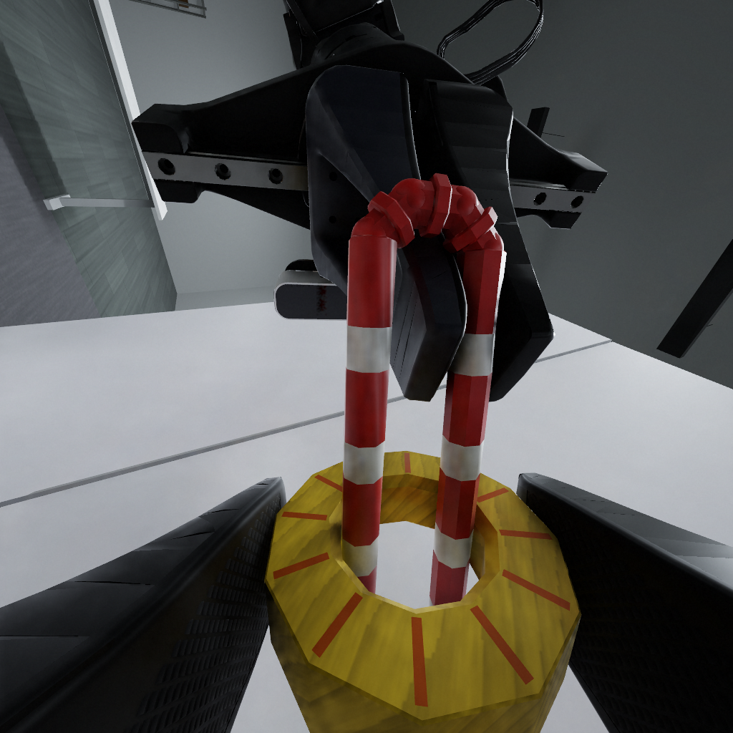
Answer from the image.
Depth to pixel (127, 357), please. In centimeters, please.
Approx. 44.4 cm.
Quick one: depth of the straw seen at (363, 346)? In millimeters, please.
Approx. 45 mm.
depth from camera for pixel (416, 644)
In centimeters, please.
Approx. 3.8 cm.
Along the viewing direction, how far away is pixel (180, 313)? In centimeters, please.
Approx. 58.6 cm.
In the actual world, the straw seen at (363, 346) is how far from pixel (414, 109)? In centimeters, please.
Approx. 9.1 cm.
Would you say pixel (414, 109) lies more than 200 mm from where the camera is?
No.
